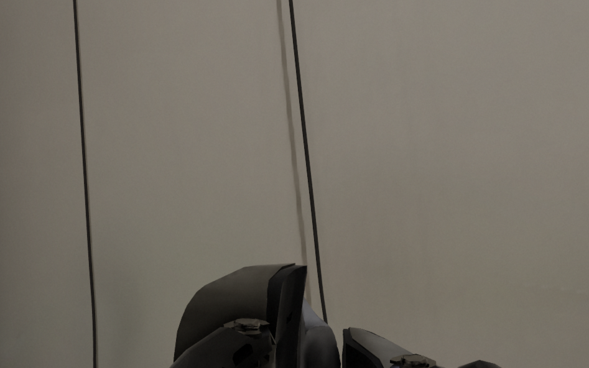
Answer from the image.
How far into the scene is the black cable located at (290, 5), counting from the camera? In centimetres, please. ~46.5 centimetres
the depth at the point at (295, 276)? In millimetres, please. ~123 millimetres
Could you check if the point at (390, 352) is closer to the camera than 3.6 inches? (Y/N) N
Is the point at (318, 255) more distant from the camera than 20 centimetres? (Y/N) Y
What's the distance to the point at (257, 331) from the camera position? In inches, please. ~3.8 inches
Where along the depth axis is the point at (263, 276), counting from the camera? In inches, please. ~4.6 inches
